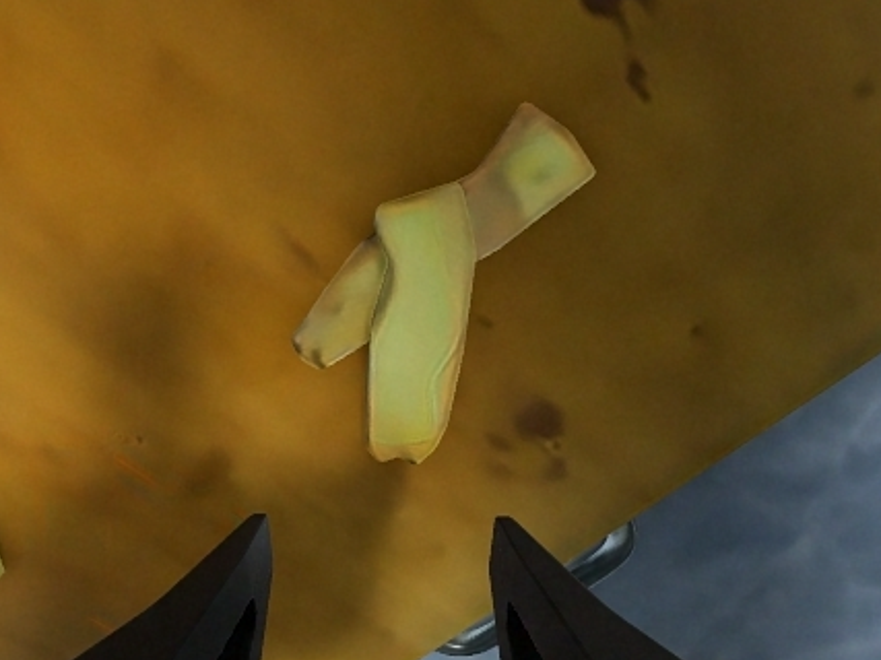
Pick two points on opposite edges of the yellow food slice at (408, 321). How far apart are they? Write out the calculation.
Real span ≈ 2.3 cm
Edge pixels: (371, 319), (465, 324)
Span in the image = √((465 - 371)² + (324 - 319)²) = 94 px
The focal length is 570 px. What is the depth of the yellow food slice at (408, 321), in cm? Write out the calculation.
Distance = focal length · real span / span in the image = 570 · 2.3 / 94 = 13.9 cm
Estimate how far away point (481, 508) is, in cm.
16.7
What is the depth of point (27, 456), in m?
0.163
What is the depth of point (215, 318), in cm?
14.2
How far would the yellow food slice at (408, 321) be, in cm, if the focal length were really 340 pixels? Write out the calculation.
Distance = focal length · real span / span in the image = 340 · 2.3 / 94 = 8.3 cm
